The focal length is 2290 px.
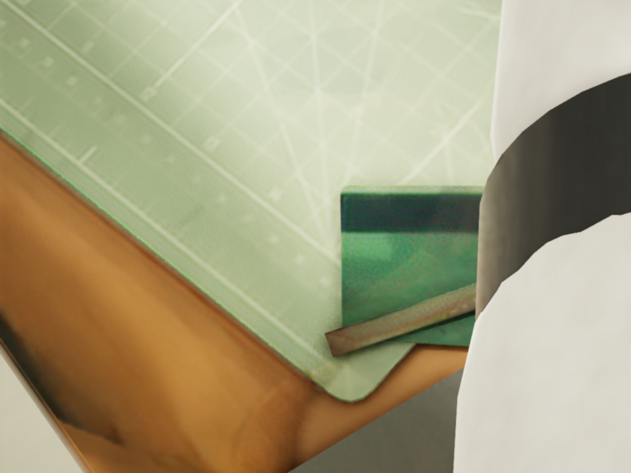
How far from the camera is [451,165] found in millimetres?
672

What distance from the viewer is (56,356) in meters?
0.66

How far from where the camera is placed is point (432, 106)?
2.229ft

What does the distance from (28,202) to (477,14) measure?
5.75 inches

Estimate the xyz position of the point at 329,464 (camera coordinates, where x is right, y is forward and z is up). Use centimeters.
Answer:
(0.4, 63.7, -6.3)

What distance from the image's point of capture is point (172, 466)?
0.64 meters

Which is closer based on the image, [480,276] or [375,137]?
[480,276]

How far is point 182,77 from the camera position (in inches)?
27.00

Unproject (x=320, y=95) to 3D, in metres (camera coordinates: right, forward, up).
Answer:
(0.001, 0.682, 0.042)

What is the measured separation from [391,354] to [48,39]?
14.5 centimetres

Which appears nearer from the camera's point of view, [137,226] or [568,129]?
[568,129]

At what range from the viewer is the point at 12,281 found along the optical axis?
2.183ft

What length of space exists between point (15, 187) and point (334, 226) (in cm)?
9.6

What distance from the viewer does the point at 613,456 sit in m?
0.23

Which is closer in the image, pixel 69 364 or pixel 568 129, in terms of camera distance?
pixel 568 129

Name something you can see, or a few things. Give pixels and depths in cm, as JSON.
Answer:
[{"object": "narrow flat strip", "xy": [434, 311], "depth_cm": 65.0}]

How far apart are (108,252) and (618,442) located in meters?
0.45

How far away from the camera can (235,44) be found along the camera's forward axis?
0.69 metres
